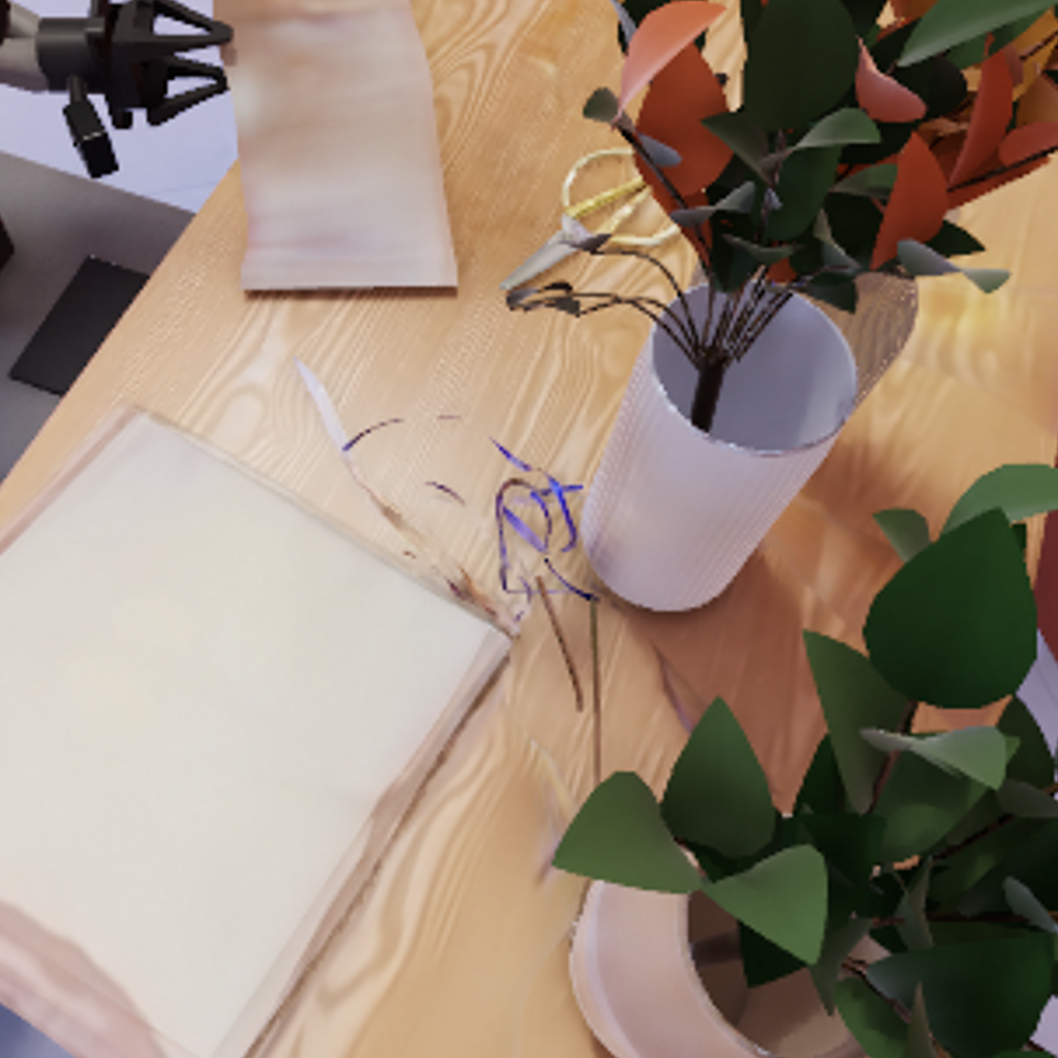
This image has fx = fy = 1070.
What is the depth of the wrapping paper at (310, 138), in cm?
80.1
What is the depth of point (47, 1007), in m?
0.52
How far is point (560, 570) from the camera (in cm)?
64.5
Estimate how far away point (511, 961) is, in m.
0.54
